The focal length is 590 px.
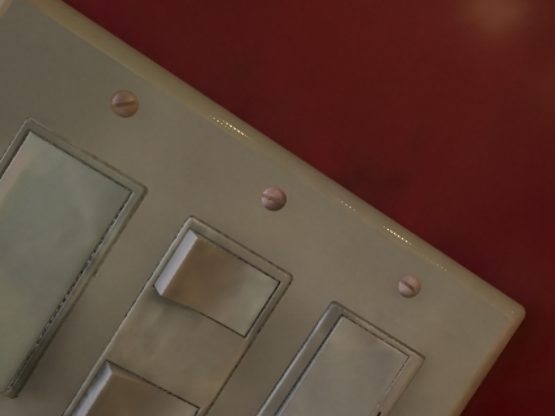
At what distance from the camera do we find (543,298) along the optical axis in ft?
0.600

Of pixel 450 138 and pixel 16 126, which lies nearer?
pixel 16 126

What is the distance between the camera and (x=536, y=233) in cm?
18.0

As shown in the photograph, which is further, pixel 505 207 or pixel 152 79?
pixel 505 207

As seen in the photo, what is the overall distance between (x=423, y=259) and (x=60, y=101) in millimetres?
106

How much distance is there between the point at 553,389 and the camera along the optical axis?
0.613 ft

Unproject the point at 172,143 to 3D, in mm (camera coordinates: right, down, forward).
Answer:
(-27, -17, 157)

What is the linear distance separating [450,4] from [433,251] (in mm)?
72

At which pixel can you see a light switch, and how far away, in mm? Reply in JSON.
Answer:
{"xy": [147, 348], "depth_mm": 161}

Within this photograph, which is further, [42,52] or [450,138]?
[450,138]

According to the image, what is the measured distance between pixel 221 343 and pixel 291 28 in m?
0.089

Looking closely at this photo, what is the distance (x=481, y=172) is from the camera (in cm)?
17.6

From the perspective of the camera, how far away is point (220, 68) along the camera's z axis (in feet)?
0.539

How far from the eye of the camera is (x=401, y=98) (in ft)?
0.560

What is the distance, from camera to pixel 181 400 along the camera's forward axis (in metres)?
0.165

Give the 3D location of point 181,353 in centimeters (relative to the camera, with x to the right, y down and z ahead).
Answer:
(-2.6, 4.0, 16.3)

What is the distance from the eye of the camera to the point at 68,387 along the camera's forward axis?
0.528 ft

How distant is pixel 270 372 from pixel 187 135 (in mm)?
69
